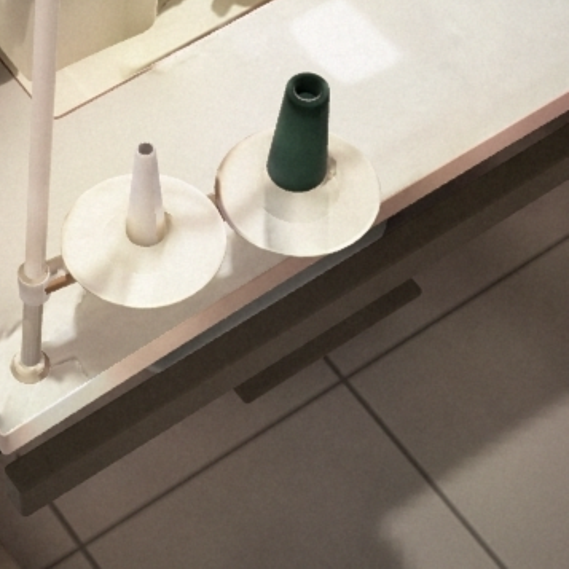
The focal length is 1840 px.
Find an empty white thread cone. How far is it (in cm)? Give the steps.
Location: (145, 215)
Edges: (129, 194), (160, 194)
Size in pixels = 160 - 129 = 31 px
Real size ≈ 2.4 cm
Depth = focal length × real size / size in pixels = 1840 × 2.4 / 31 = 142.5 cm
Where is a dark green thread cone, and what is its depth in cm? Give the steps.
Location: (303, 137)
Edges: (275, 129), (328, 135)
Size in pixels = √((328 - 275)² + (135 - 129)²) = 53 px
Real size ≈ 4.1 cm
Depth = focal length × real size / size in pixels = 1840 × 4.1 / 53 = 142.3 cm
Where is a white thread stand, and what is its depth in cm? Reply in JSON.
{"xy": [297, 215], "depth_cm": 147.2}
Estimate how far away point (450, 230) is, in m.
2.23
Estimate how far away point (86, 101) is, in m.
1.71
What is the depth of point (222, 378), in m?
2.12
